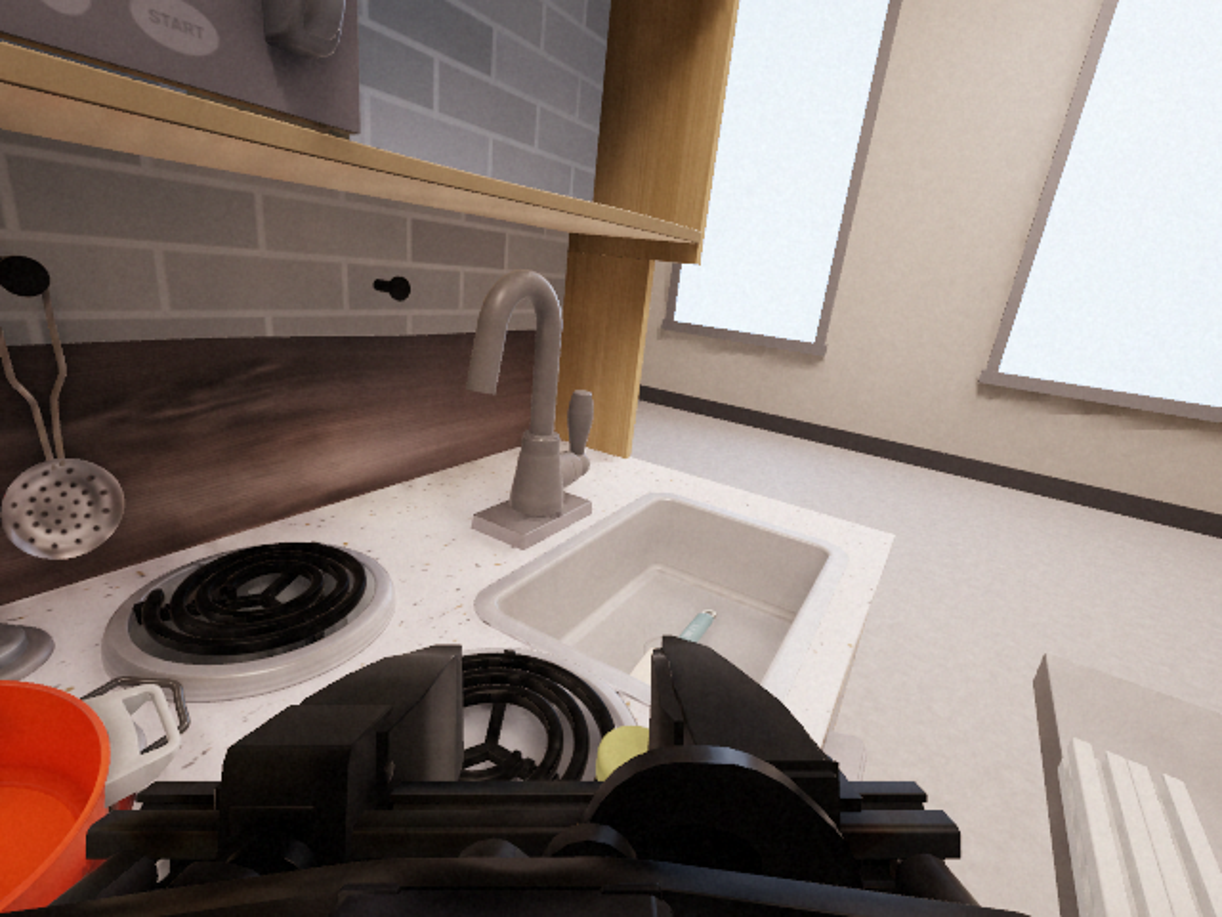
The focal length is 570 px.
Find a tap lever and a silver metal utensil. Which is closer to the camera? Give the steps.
Tap lever: pixel (581, 430), depth ≈ 47.8 cm
Silver metal utensil: pixel (54, 470), depth ≈ 29.6 cm
Compare the depths: 29.6 < 47.8
Closer to the camera: silver metal utensil
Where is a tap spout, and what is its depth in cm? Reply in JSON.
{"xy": [547, 390], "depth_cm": 42.3}
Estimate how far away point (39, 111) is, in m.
0.20
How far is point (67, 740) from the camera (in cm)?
18.7
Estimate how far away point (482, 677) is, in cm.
26.4
